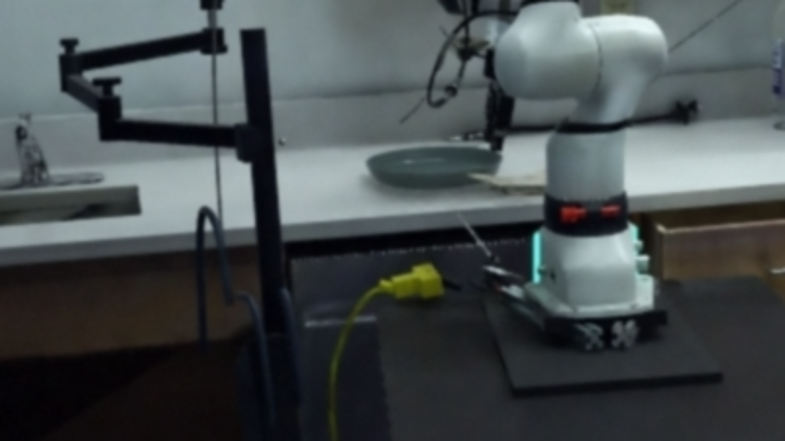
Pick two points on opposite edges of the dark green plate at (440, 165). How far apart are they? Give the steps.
Real span ≈ 23.7 cm
Edges: (366, 168), (499, 168)
Apparent span = 499 - 366 = 133 px
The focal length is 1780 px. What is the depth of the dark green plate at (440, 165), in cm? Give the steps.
Depth = focal length * real span / apparent span = 1780 * 23.7 / 133 = 317.2 cm
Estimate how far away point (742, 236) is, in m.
2.971
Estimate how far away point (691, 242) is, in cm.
295.3
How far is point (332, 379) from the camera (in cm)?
272.1
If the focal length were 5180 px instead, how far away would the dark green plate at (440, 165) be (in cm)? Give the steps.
Depth = focal length * real span / apparent span = 5180 * 23.7 / 133 = 923.1 cm
